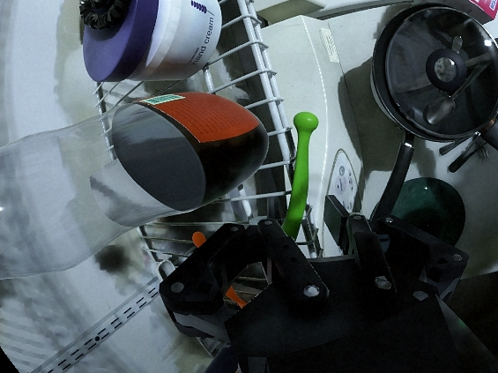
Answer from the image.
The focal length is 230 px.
Question: Do I correct left or right to get aligned with the glass lid seen at [437, 80]?
a: right
b: left
Answer: a

Question: If the gripper moves 0.033m in the direction it points, is it still short of the glass lid seen at [437, 80], or not?
a: No
b: Yes
Answer: b

Question: Figure out whether the black frying pan seen at [378, 63] lies left or right of the hand.
a: left
b: right
Answer: b

Question: What's the sideways correction so the jaws line up with the spot at pixel [322, 54]?
a: left 0.08m
b: right 0.08m
Answer: b

Question: Side of the spot at pixel [130, 342] with respect to the end effector: left or right?
a: left
b: right
Answer: a

Question: Across and up/down, how far is the spot at pixel [373, 123] from where the TCP is pointing?
a: left 0.19m, down 0.04m
b: left 0.19m, up 0.04m
c: right 0.19m, down 0.04m
d: right 0.19m, up 0.04m
Answer: d

Question: Estimate how much forward motion is left before the fingertips come level with the black frying pan seen at [378, 63].
a: 0.16m
b: 0.10m
Answer: a

Question: Forward gap along the gripper's pointing direction between gripper tips and the spot at pixel [322, 54]?
a: 0.48m
b: 0.26m
Answer: b

